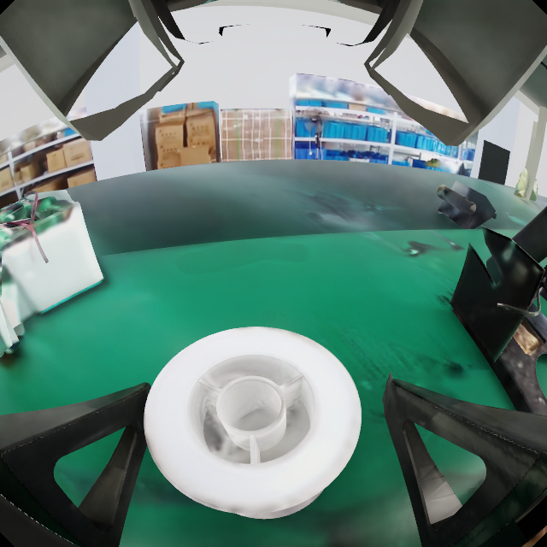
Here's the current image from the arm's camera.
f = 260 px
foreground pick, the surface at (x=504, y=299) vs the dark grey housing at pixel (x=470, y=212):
the surface at (x=504, y=299)
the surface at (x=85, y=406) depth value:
52mm
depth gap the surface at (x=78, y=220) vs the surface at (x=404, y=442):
116mm
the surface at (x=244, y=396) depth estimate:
82mm
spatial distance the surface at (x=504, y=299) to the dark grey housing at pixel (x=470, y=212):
321mm
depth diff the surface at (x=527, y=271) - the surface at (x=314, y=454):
44mm
